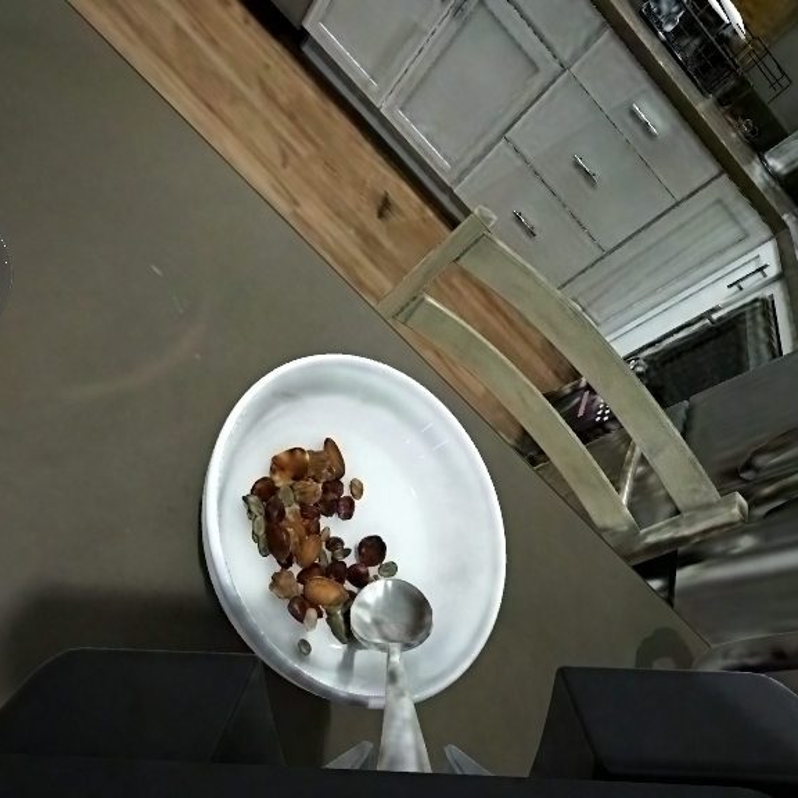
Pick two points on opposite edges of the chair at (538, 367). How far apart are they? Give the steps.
Actual span ≈ 43.5 cm
Edge pixels: (428, 253), (702, 538)
Span in pixels = √((702 - 428)² + (538 - 253)²) = 395 px
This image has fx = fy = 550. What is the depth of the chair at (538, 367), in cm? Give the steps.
Depth = focal length × actual span / span in pixels = 550 × 43.5 / 395 = 60.6 cm
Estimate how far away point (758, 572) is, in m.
0.806
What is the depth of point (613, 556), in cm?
46.7
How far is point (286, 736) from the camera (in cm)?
25.8
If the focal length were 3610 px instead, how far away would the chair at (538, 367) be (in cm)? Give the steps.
Depth = focal length × actual span / span in pixels = 3610 × 43.5 / 395 = 397.6 cm
